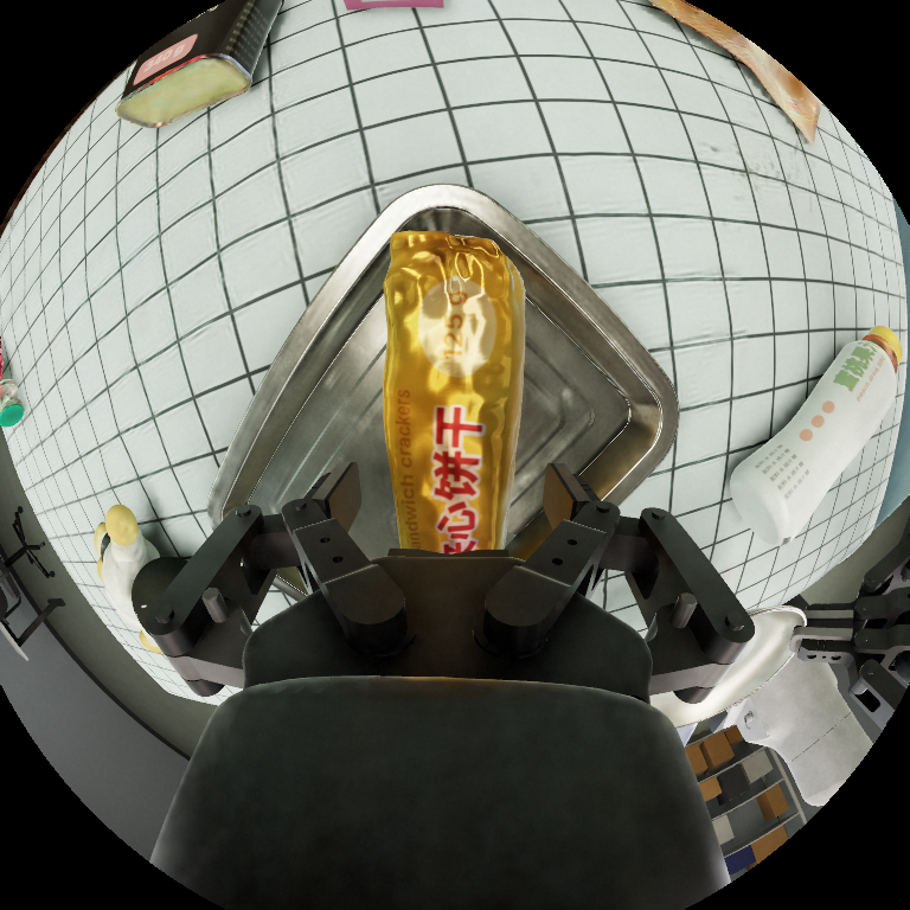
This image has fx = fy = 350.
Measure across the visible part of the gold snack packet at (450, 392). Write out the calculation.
Actual span ~ 5.1 cm
Edge pixels: (382, 392), (522, 393)
Apparent span = sqrt((522 - 382)**2 + (393 - 392)**2) = 140 px
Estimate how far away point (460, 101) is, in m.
0.112
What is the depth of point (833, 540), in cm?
21.5
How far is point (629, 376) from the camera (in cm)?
15.1
